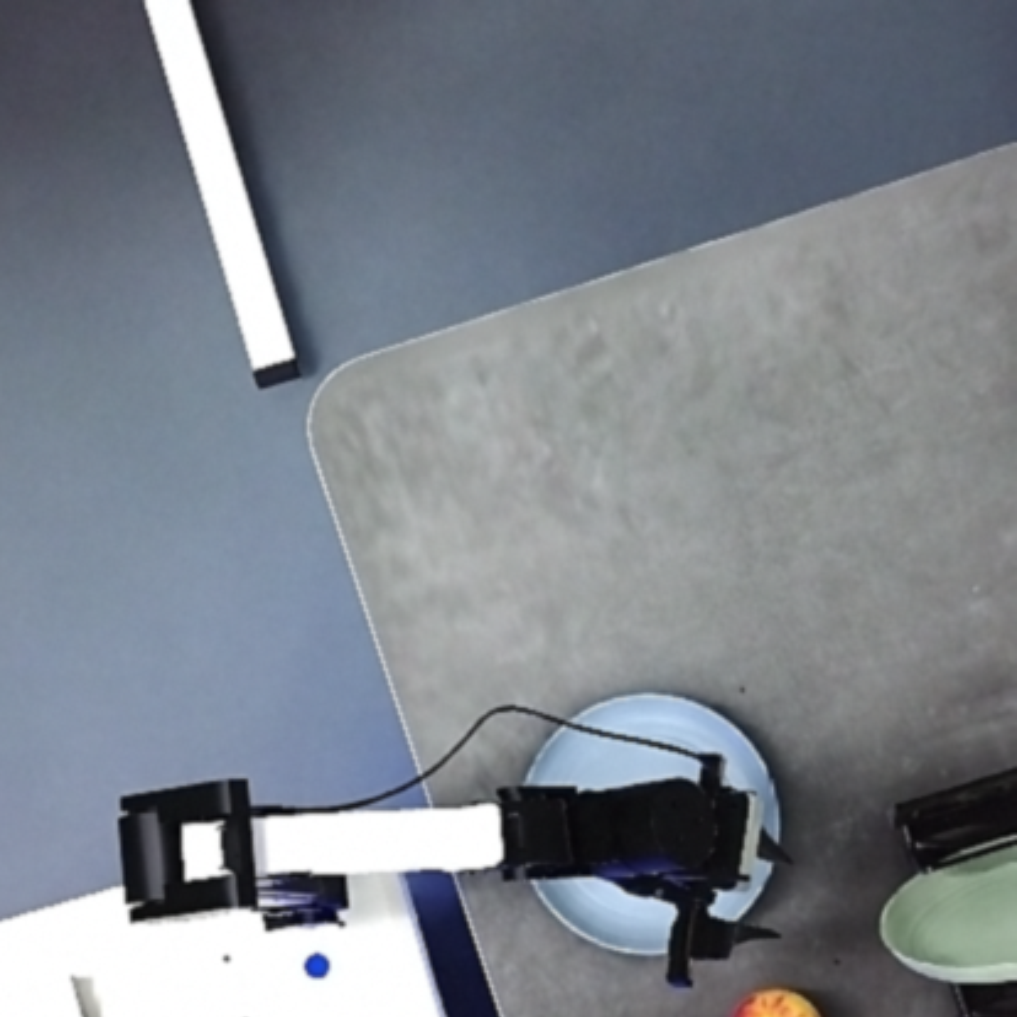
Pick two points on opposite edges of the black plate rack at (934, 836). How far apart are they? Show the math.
Real span ≈ 5.4 cm
Edges: (950, 788), (972, 859)
Span in pixels = √((972 - 950)² + (859 - 788)²) = 74 px
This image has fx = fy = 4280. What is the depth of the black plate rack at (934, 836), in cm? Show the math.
Depth = focal length × real span / span in pixels = 4280 × 5.4 / 74 = 312.3 cm
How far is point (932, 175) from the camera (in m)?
3.26
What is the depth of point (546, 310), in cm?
326.8
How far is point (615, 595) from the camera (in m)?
3.24
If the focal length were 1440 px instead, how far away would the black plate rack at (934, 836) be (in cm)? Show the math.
Depth = focal length × real span / span in pixels = 1440 × 5.4 / 74 = 105.1 cm
